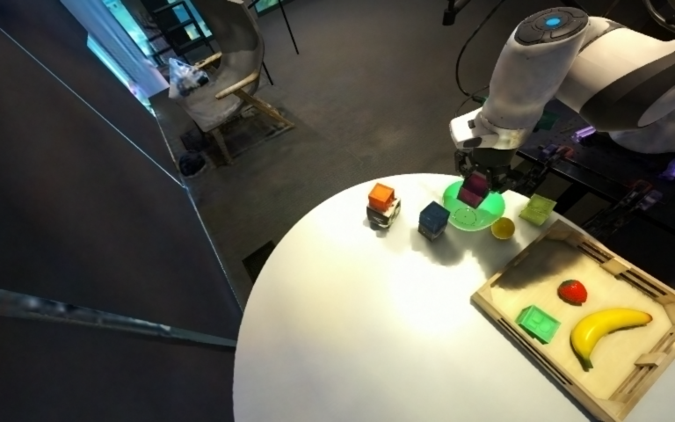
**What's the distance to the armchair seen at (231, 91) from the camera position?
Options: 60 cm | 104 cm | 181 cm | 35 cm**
181 cm

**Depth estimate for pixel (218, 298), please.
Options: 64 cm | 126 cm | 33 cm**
126 cm

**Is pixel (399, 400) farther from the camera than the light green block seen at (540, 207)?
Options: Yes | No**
No

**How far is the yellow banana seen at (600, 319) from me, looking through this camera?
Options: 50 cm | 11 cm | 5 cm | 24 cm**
50 cm

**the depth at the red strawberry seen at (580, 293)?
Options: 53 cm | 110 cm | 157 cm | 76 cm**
53 cm

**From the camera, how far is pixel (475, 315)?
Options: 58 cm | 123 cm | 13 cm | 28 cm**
58 cm

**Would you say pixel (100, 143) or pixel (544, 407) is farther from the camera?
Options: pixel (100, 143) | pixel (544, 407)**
pixel (100, 143)

